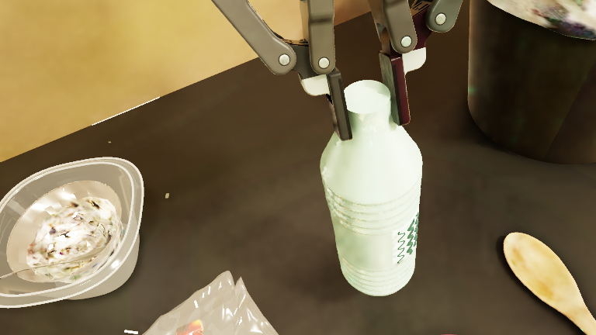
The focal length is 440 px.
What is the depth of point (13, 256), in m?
0.45
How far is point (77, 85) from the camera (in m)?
0.62
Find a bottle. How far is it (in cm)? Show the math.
Pixel: (364, 181)
Edges: (324, 188), (420, 188)
Size in pixels = 420 - 324 = 96 px
True size: about 6.0 cm
Distance = focal length * true size / size in pixels = 440 * 6.0 / 96 = 27.5 cm
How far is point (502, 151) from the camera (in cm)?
52.2
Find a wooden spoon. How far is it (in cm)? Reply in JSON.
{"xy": [541, 260], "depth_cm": 42.8}
